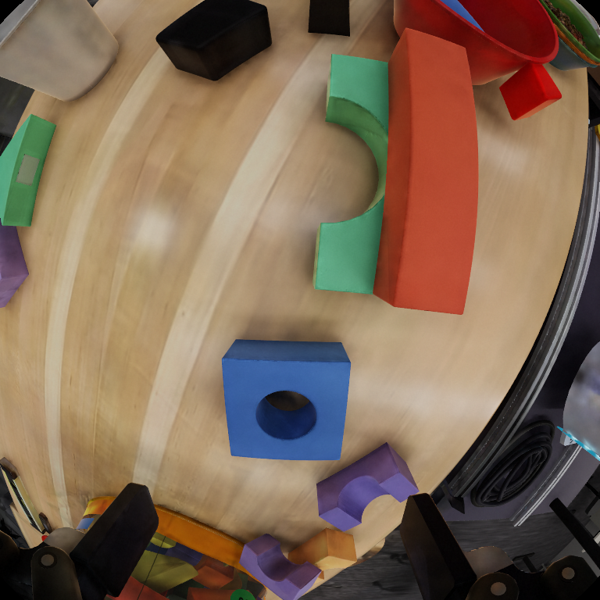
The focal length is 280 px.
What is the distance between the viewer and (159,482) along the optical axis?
0.22 m

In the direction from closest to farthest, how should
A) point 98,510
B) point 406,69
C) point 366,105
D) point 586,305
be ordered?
point 406,69 → point 366,105 → point 98,510 → point 586,305

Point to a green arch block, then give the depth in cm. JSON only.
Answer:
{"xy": [341, 255], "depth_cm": 14.8}

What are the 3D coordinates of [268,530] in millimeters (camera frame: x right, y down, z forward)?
(-34, 249, 230)

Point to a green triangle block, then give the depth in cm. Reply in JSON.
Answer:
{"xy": [19, 171], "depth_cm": 14.1}

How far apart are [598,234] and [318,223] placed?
0.48 m

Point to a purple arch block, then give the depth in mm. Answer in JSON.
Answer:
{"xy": [342, 504], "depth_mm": 183}

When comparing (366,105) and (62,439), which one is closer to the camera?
(366,105)

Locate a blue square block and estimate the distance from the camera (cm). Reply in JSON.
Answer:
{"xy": [251, 371], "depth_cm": 15.7}

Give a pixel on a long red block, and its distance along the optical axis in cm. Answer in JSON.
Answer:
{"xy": [434, 222], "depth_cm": 10.8}

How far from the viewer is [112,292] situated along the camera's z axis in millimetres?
189

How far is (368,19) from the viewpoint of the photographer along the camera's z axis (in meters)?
0.15

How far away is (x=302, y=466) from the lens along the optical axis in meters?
0.21

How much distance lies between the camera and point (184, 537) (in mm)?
203

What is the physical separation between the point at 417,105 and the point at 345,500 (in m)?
0.27

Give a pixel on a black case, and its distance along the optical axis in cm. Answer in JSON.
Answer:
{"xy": [220, 31], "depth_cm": 11.5}

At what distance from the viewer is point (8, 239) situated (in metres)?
0.16

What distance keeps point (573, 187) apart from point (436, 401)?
10.03 inches

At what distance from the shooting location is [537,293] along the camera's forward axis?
0.19 metres

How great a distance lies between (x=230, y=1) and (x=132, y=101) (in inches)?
4.46

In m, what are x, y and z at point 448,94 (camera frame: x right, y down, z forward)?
(0.072, -0.100, 0.097)

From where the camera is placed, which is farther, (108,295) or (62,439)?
(62,439)

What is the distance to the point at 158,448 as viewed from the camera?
0.21 metres
